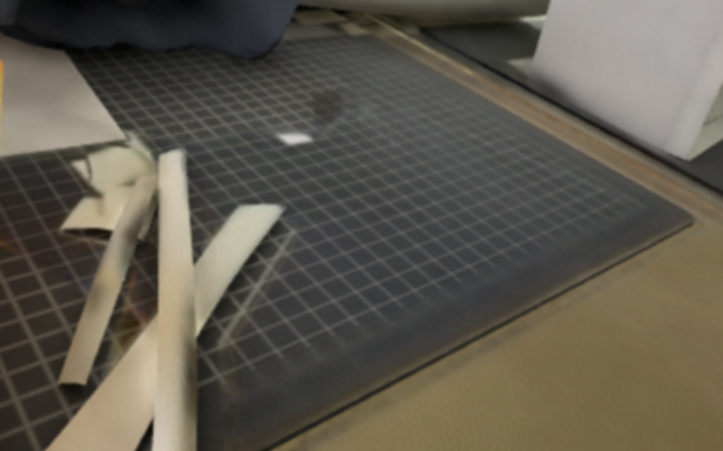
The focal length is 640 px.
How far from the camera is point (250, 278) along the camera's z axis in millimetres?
228

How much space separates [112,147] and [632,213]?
0.24m

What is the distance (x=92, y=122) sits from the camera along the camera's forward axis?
29.9 cm

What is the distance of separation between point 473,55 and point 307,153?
0.21 metres

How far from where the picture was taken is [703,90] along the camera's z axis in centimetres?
34.6

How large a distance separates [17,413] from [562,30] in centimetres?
36.4

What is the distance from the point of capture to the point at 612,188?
0.33 m

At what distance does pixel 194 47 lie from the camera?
0.39 meters

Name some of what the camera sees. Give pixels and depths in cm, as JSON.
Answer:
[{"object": "long paper strip", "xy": [172, 440], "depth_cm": 16.4}, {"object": "off-white scrap", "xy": [107, 178], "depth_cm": 26.1}, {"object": "off-white strip", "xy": [79, 448], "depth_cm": 16.0}, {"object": "thin paper strip", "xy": [120, 260], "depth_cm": 21.9}]

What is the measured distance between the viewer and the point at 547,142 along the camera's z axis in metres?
0.36

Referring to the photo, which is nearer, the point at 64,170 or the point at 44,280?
the point at 44,280

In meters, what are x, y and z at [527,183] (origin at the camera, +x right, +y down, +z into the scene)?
(0.082, -0.021, 0.317)

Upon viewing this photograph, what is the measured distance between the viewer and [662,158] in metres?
0.37

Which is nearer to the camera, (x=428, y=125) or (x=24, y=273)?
(x=24, y=273)

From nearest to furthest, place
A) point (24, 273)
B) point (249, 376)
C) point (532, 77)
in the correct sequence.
1. point (249, 376)
2. point (24, 273)
3. point (532, 77)

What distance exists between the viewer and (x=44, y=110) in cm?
30.1

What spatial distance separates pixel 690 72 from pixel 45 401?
34.6cm

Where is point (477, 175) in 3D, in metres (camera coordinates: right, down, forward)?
(0.057, -0.025, 0.316)
